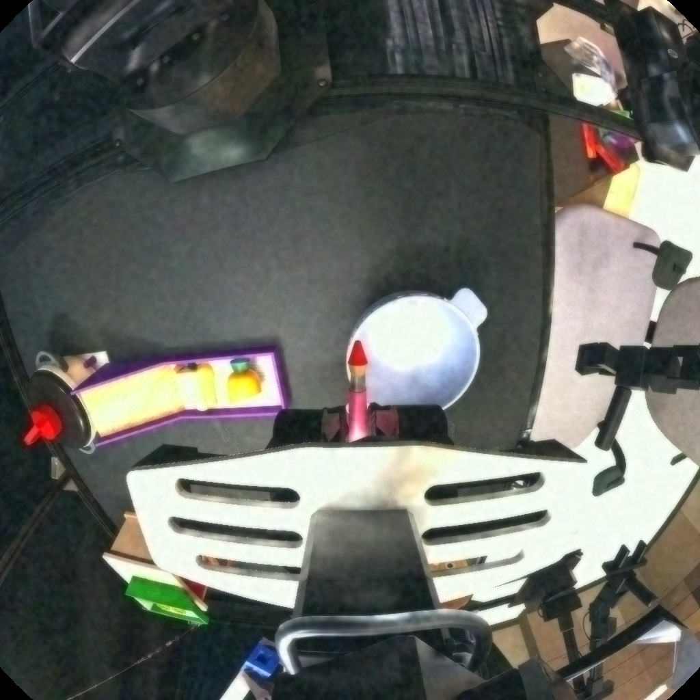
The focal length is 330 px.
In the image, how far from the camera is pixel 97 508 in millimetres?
444

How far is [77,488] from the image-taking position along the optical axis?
403 millimetres

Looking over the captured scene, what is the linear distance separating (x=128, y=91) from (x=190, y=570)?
0.265m

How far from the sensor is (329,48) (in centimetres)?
20.9

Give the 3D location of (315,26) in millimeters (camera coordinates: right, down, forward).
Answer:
(-28, -265, 171)

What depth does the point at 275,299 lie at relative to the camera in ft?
1.005

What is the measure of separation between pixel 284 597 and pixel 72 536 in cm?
61.5

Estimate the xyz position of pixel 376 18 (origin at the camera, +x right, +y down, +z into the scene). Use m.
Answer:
(0.025, -0.315, 0.194)

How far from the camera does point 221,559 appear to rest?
498mm

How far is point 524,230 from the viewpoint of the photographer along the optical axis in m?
0.281

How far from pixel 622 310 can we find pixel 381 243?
2.356 feet

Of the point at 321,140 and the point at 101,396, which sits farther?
the point at 101,396

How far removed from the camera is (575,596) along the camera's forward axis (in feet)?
1.540

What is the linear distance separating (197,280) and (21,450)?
0.436m

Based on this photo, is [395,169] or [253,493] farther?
[253,493]

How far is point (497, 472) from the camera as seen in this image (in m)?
0.080
